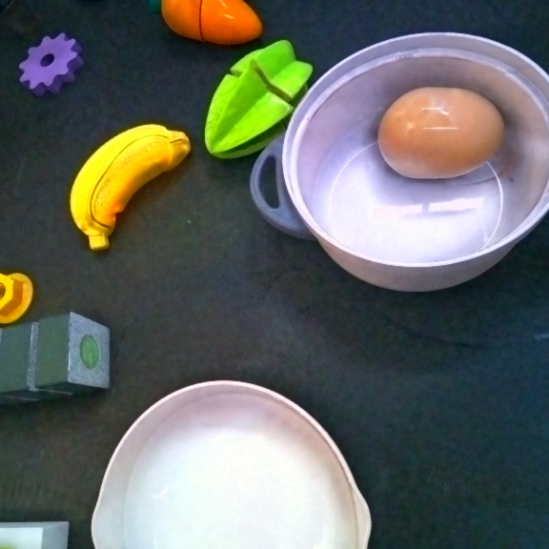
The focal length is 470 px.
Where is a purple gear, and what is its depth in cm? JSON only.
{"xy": [59, 57], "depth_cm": 36.2}
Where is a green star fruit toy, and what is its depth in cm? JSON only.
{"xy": [251, 115], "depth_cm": 26.2}
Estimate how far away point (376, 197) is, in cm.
25.3
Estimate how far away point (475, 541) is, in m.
0.193
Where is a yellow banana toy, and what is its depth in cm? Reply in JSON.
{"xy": [129, 151], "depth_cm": 27.7}
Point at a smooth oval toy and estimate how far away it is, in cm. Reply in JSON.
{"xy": [435, 137], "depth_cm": 21.3}
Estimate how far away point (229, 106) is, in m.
0.257
